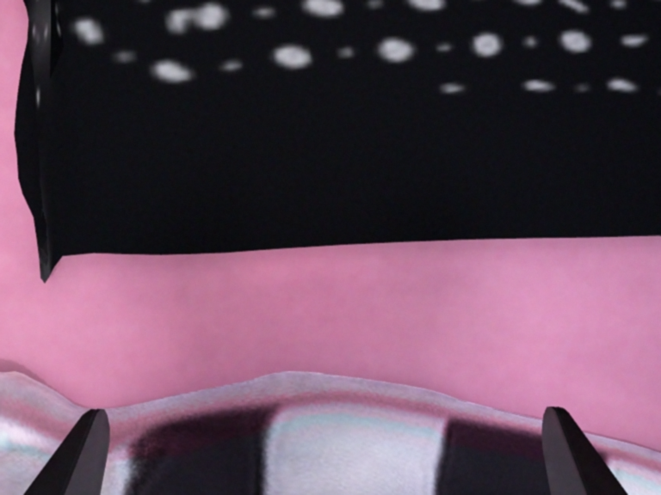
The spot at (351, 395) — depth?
227 millimetres
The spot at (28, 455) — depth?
215 millimetres
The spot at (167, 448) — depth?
218 millimetres
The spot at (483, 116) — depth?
223 millimetres
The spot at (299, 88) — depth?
223 millimetres
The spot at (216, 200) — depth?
224 millimetres
